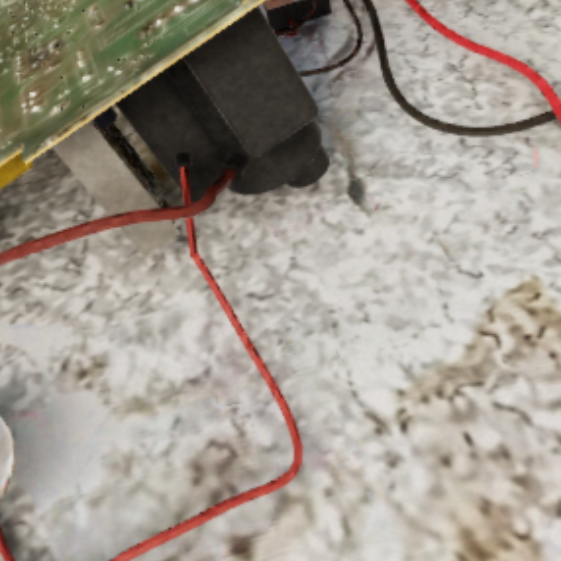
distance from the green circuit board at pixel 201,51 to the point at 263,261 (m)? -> 0.073
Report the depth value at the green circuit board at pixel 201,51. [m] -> 0.218
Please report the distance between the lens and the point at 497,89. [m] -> 0.296
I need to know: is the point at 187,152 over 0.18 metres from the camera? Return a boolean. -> true
